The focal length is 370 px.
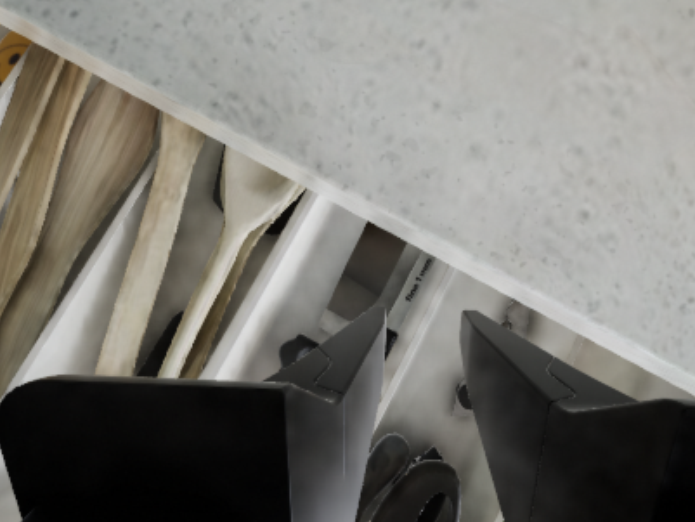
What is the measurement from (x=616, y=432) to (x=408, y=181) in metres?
0.086

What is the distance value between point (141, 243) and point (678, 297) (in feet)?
0.843

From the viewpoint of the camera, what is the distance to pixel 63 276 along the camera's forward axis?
9.96 inches

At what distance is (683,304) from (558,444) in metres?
0.098

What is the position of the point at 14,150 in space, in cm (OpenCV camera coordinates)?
(-18.7, -6.7, 23.7)

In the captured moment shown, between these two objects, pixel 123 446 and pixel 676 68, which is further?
pixel 676 68

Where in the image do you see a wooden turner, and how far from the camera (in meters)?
[37, 77], 0.228 meters

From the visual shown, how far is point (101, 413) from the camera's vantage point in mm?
40

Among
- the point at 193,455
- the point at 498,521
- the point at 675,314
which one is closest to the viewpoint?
the point at 193,455

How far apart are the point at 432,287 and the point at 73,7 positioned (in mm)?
201

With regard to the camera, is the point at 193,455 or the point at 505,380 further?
the point at 505,380

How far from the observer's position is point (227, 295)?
238mm

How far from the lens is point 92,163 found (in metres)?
0.241

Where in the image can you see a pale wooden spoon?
[241, 177]

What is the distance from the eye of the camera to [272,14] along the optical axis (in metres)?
0.115

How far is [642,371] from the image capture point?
257mm

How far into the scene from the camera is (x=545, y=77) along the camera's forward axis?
11.1cm

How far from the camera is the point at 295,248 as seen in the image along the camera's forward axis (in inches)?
9.36

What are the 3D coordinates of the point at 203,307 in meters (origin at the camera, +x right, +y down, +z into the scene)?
(-0.079, 0.025, 0.228)
